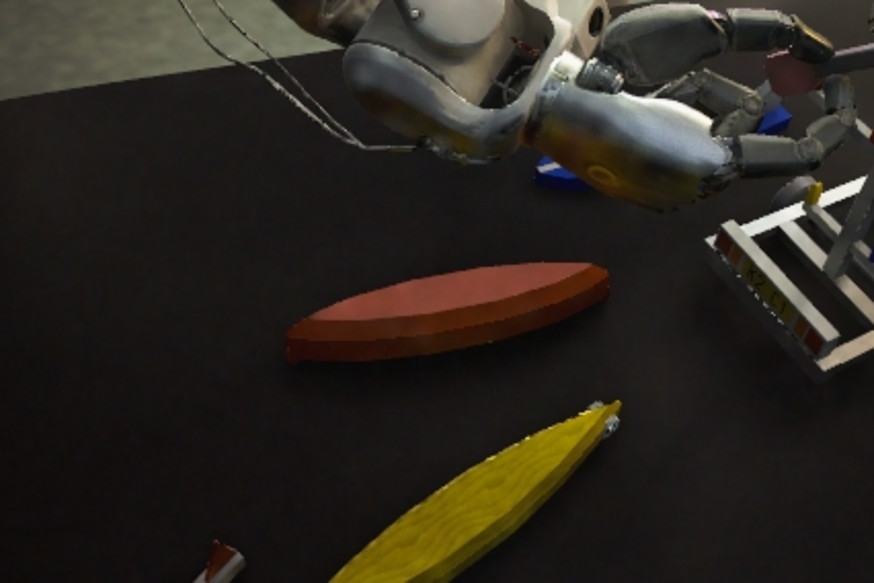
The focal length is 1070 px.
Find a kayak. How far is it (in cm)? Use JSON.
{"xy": [479, 524], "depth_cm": 61.8}
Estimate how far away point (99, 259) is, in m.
0.751
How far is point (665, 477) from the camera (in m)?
0.688
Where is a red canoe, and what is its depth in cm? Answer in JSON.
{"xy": [388, 311], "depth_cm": 70.4}
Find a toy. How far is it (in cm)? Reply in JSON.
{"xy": [218, 561], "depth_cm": 58.9}
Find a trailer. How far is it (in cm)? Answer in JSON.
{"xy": [848, 249], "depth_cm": 75.0}
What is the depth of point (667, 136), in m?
0.559
